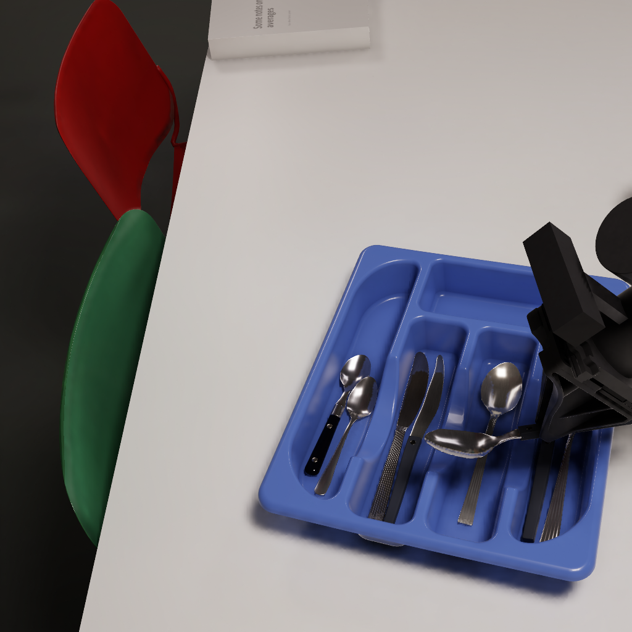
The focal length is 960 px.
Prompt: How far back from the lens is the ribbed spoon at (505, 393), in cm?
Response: 92.8

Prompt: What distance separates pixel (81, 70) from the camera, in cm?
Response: 149.9

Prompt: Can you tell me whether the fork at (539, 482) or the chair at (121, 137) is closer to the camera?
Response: fork

